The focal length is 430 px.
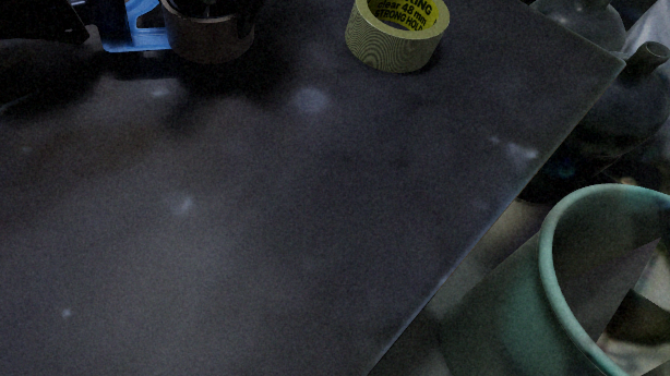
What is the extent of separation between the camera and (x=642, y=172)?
1.342 meters

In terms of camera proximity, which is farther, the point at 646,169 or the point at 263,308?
the point at 646,169

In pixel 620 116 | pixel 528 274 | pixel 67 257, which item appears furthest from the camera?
pixel 620 116

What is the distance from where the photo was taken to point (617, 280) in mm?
873

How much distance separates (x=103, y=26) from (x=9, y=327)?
0.850 ft

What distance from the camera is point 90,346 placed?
281mm

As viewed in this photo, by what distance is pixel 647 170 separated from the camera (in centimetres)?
132.4

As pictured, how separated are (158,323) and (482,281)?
83.4 cm

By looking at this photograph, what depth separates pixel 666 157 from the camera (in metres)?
1.253

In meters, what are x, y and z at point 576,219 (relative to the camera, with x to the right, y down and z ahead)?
(0.430, 0.051, 0.910)

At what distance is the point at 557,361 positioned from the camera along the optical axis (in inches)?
30.45

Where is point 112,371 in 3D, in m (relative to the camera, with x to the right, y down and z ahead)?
(-0.151, 0.123, 0.278)

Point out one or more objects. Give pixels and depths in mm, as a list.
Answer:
- tape core (228, 47): 366 mm
- green bucket (627, 340): 741 mm

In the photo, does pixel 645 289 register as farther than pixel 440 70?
Yes

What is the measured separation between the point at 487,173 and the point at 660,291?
1.790 ft

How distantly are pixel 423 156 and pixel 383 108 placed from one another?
0.211 feet

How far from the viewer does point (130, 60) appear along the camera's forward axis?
0.409m

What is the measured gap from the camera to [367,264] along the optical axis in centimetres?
36.4
